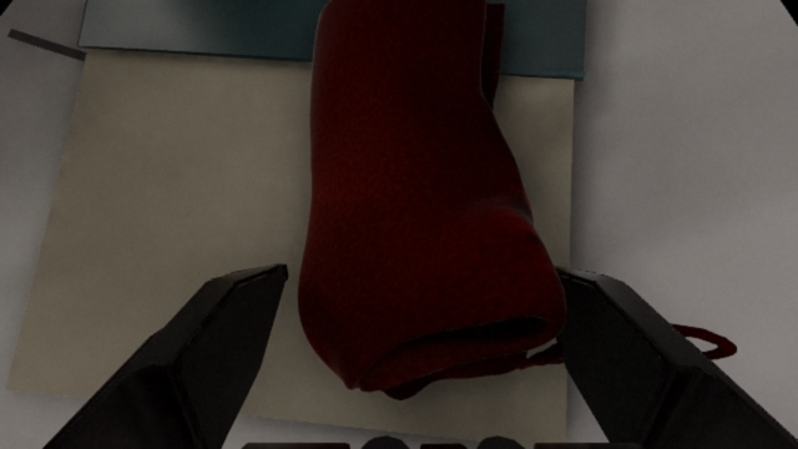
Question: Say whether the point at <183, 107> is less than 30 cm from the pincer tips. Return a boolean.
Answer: True

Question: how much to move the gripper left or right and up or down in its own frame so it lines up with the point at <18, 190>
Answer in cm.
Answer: left 17.6 / up 1.1

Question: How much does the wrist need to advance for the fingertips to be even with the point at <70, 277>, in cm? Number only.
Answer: 1.8

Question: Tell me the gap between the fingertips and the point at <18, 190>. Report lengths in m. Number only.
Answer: 0.183

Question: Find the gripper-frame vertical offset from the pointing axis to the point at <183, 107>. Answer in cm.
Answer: up 4.6

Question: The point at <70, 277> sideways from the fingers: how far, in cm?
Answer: left 13.4

